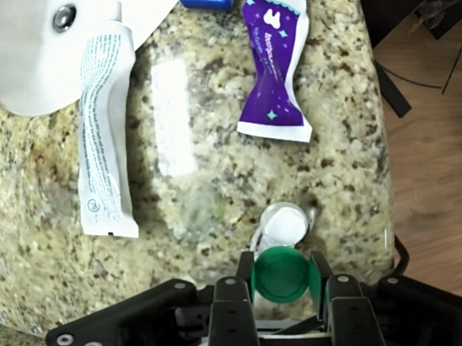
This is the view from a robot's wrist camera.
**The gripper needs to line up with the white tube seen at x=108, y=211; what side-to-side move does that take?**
Left by 11.2 centimeters

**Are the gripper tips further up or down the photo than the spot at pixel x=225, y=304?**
Up

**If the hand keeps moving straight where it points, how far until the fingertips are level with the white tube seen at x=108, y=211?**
1.7 centimeters

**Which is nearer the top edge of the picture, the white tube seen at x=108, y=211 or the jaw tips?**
The white tube seen at x=108, y=211

